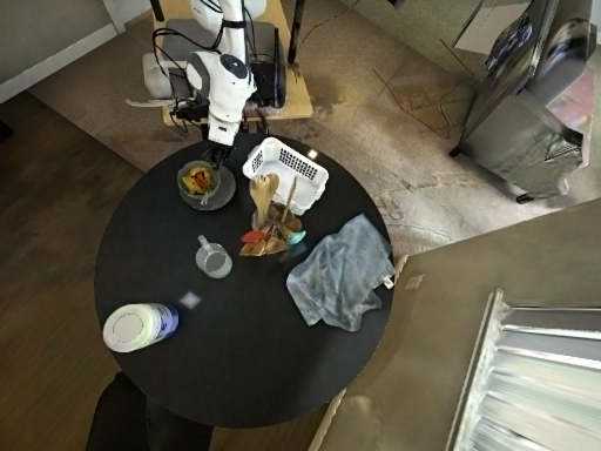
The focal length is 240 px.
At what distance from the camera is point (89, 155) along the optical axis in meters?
1.62

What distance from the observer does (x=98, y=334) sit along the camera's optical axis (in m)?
1.33

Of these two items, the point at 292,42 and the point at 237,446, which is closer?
the point at 292,42

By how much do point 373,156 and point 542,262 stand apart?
1.46 meters

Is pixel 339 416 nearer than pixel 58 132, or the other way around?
pixel 339 416

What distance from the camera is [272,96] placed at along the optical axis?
110.3 cm

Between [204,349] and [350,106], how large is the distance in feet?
7.28

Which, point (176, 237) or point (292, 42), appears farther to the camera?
point (292, 42)

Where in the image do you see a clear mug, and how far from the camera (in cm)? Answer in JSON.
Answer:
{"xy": [216, 256], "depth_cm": 82.0}

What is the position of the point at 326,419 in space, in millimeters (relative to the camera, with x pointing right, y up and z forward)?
(150, -1106, 1353)

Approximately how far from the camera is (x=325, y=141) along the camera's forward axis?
6.642 ft

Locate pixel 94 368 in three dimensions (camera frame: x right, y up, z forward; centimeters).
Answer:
(-110.9, -76.8, 127.9)

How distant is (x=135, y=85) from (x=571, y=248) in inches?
105.68

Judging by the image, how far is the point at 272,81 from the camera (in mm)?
1131

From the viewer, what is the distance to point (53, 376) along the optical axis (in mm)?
1239

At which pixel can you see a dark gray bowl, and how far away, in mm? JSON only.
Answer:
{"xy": [215, 181], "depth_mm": 865}

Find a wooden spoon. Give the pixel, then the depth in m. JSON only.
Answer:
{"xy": [274, 188], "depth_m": 0.730}

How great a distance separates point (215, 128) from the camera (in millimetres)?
638

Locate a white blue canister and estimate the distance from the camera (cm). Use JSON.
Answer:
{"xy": [117, 330], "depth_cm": 55.2}

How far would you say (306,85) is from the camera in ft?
7.16

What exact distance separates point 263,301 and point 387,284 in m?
0.48

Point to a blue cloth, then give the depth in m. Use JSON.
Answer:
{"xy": [326, 287], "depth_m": 0.875}
